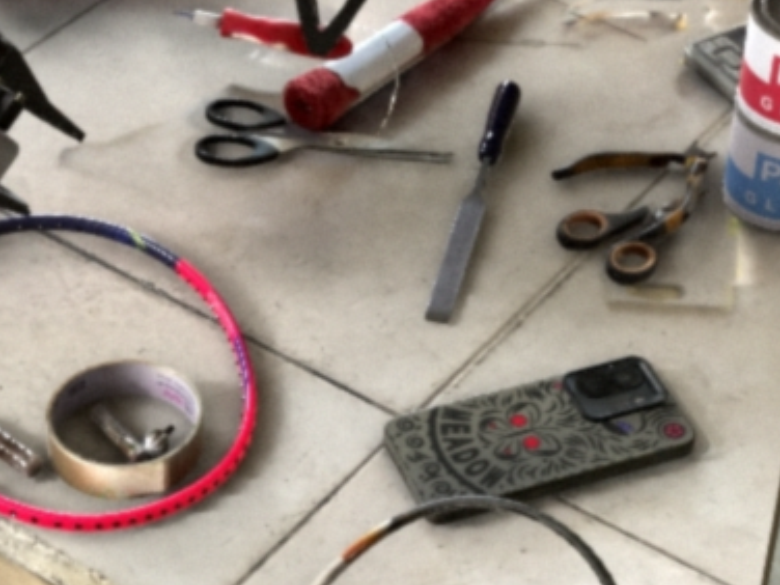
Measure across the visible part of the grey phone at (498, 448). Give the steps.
Physical span ≈ 16.3 cm
Opposite edges: (400, 474), (676, 403)
Span in the image = sqrt((676 - 400)^2 + (474 - 403)^2) = 285 px
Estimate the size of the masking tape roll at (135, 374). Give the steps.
Physical span ≈ 8.2 cm
Opposite edges: (46, 429), (203, 429)
Span in the image = 203 - 46 = 157 px
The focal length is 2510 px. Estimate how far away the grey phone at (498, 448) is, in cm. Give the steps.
Depth = focal length * physical span / span in the image = 2510 * 16.3 / 285 = 143.6 cm
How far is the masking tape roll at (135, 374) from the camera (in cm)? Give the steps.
Depth = focal length * physical span / span in the image = 2510 * 8.2 / 157 = 131.1 cm
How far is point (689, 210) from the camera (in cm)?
154.7
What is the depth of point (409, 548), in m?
1.32
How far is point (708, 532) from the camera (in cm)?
135.2
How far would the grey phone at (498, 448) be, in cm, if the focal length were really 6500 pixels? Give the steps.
Depth = focal length * physical span / span in the image = 6500 * 16.3 / 285 = 371.8 cm
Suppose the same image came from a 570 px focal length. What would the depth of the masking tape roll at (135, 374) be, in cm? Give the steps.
Depth = focal length * physical span / span in the image = 570 * 8.2 / 157 = 29.8 cm
